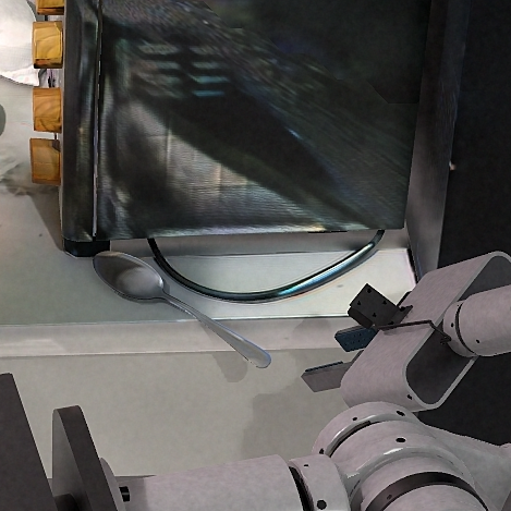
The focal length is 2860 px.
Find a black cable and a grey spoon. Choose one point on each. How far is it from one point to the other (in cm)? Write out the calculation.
Black cable: pixel (230, 296), depth: about 256.8 cm
Grey spoon: pixel (148, 281), depth: about 258.4 cm
Offset in the image plane: about 7.4 cm
Depth offset = 258.4 - 256.8 = 1.6 cm
Straight-line distance = sqrt(offset in the image plane^2 + depth offset^2) = sqrt(7.4^2 + 1.6^2) = 7.6 cm
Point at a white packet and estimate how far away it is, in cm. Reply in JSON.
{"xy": [1, 39], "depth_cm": 280.6}
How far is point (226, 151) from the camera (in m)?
2.532
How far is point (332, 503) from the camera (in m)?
1.827
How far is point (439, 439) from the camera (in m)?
1.921
